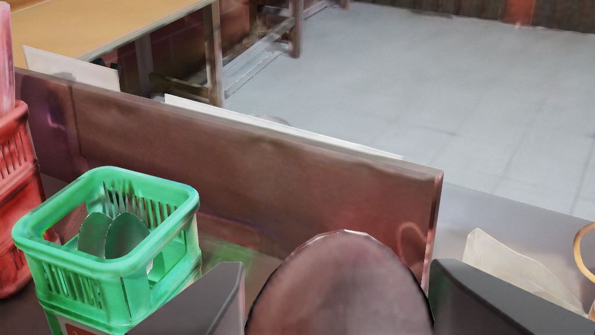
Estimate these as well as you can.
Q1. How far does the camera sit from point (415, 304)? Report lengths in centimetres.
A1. 10.7

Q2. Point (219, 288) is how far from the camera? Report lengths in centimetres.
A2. 9.3

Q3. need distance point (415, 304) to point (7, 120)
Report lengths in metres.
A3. 0.537

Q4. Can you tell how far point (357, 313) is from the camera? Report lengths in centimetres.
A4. 11.2

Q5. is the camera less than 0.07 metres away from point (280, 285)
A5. Nope.

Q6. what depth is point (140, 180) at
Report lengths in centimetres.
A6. 47.6

